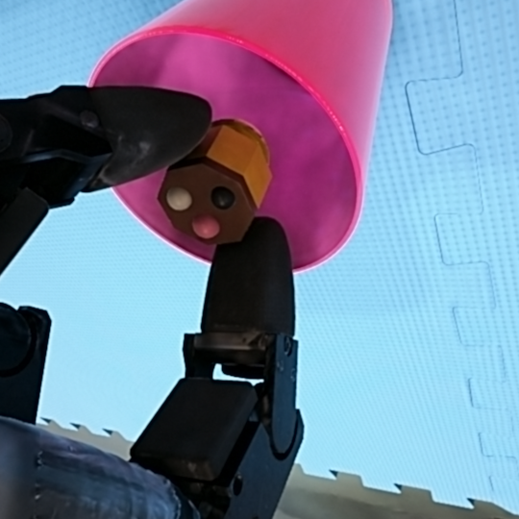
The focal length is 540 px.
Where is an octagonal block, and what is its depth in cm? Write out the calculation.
Position in the image: (224, 158)
Edges: (189, 236), (246, 122)
Apparent size = √((246 − 189)² + (236 − 122)²) = 127 px
Actual size ≈ 3.2 cm
Depth = focal length × actual size / apparent size = 540 × 3.2 / 127 = 13.6 cm
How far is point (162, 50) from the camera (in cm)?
15.2
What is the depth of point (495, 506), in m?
1.272
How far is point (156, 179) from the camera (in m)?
0.165
